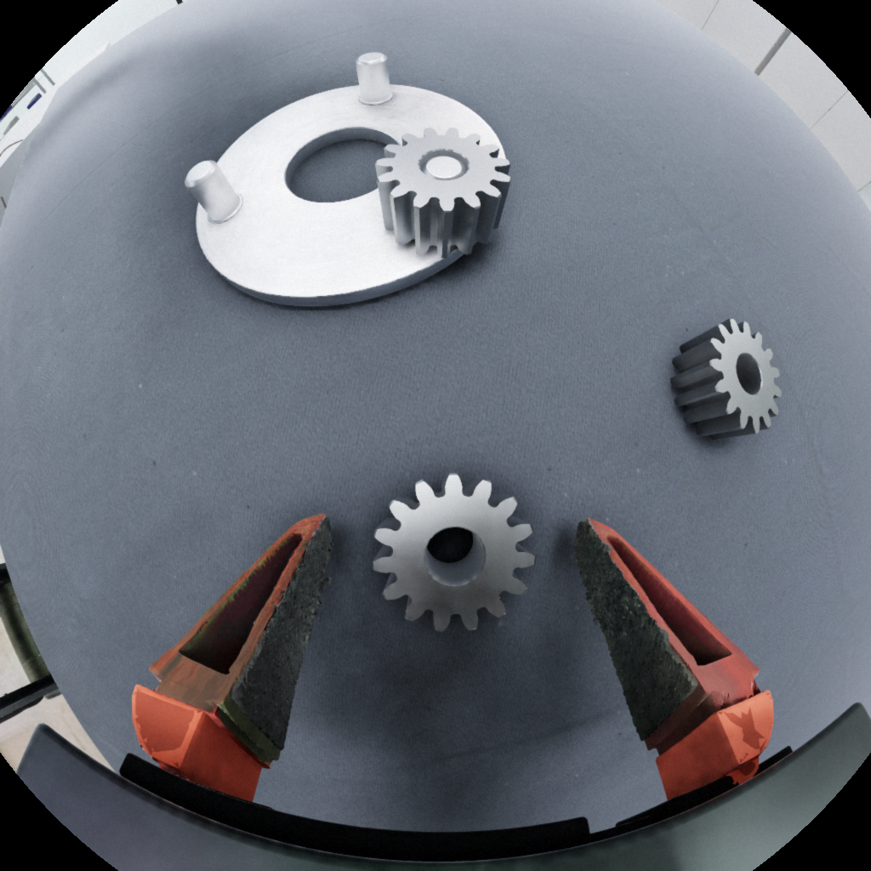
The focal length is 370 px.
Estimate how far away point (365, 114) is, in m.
0.13
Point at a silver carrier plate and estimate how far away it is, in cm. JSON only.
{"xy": [275, 242], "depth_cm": 11.7}
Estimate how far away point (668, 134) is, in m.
0.14
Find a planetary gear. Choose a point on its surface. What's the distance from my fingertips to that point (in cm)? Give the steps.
Where the fingertips would meet: at (454, 549), depth ≈ 9.7 cm
Planetary gear: at (446, 509), depth ≈ 9.1 cm
Ahead = object depth - fingertip depth = 9.1 - 9.7 = -0.6 cm
Right of the fingertips ≈ -0.3 cm
Down from the fingertips ≈ -1.2 cm
Distance = sqrt(ahead^2 + right^2 + down^2) = sqrt((-0.6)^2 + (-0.3)^2 + (-1.2)^2) = 1.4 cm
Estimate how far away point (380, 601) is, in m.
0.11
